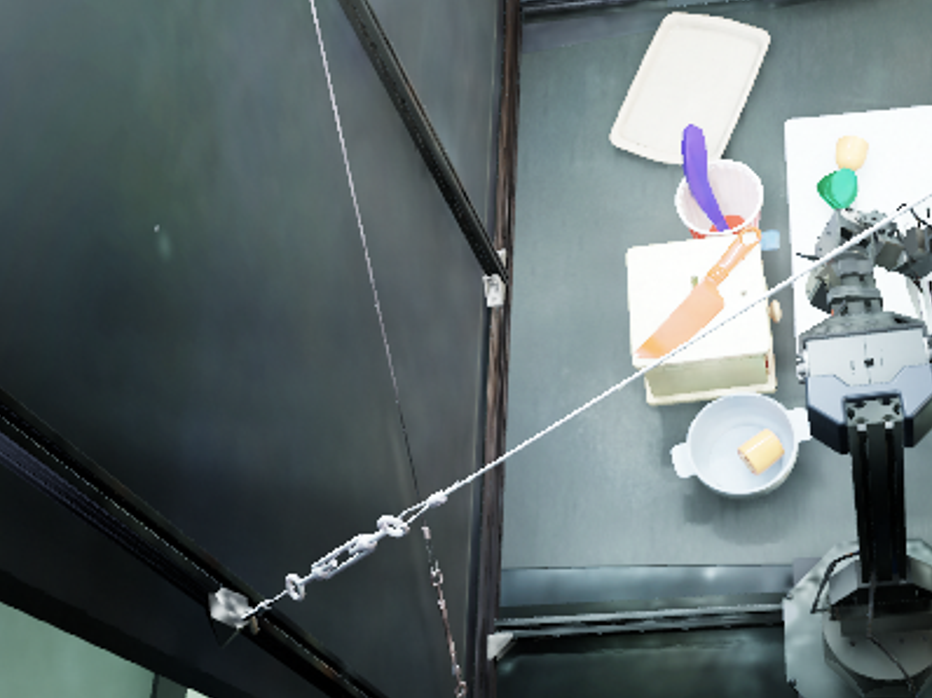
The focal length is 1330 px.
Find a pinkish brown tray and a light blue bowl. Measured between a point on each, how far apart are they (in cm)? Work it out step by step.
Pinkish brown tray: pixel (710, 83), depth ≈ 171.0 cm
Light blue bowl: pixel (706, 441), depth ≈ 149.7 cm
Offset across the image ≈ 45.5 cm
Depth offset = 171.0 - 149.7 = 21.3 cm
Distance = √(offset across the image² + depth offset²) = √(45.5² + 21.3²) = 50.2 cm
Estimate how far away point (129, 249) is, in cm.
80.1
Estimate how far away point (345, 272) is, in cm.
115.2
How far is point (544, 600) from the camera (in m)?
1.465
